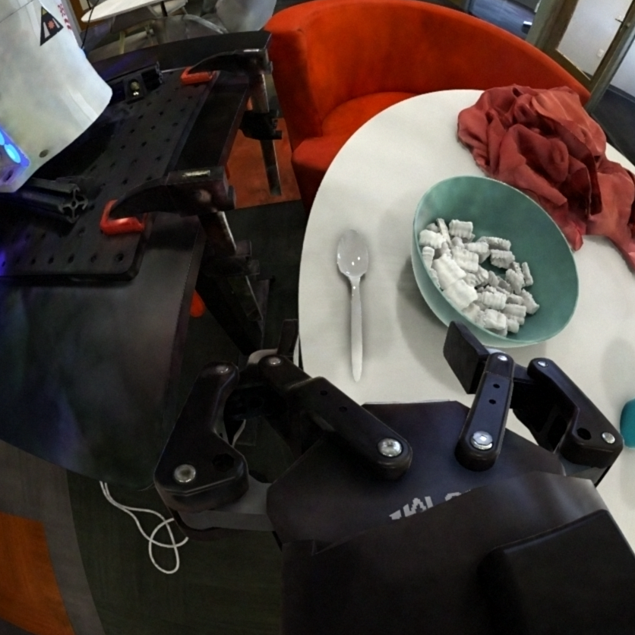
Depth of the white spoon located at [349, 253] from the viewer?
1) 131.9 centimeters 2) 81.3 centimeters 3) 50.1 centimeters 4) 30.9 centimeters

4

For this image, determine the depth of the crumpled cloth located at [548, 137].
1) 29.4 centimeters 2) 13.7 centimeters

1

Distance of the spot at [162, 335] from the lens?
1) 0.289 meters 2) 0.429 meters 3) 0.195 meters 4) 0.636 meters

3

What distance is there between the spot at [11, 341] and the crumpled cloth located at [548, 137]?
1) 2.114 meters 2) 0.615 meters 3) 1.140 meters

2

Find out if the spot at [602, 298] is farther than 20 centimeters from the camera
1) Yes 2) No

1

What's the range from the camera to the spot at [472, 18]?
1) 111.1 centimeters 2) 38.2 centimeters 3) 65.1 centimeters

3

